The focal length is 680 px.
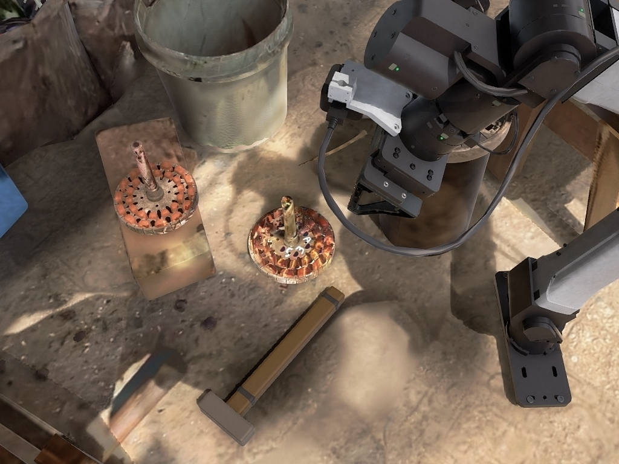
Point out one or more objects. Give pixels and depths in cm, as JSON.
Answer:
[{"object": "small stator", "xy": [308, 246], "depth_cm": 103.0}, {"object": "grey plastic bucket", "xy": [242, 53], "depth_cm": 94.8}, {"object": "hammer", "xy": [236, 403], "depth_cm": 89.3}, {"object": "orange segmented disc", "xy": [159, 196], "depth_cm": 99.5}, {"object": "wooden block", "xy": [153, 273], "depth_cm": 95.1}]

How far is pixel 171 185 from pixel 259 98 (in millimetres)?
194

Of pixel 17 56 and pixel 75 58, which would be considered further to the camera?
pixel 75 58

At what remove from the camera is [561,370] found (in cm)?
89.9

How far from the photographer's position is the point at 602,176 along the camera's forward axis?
866mm

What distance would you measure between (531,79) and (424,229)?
1.640ft

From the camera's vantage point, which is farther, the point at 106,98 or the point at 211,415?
the point at 106,98

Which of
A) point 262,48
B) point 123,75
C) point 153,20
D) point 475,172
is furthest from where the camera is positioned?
point 123,75

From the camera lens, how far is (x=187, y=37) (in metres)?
1.154

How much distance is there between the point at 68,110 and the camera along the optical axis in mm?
1131

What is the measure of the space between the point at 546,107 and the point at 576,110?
466 millimetres

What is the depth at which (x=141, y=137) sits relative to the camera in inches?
42.70

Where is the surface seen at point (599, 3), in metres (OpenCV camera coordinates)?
(0.216, -0.170, 0.501)

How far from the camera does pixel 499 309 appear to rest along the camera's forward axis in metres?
0.958

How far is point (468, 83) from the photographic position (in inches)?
20.91

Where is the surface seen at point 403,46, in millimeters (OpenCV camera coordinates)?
(69, -137, 499)

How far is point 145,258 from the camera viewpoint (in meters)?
0.961

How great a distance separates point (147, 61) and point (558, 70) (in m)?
0.948
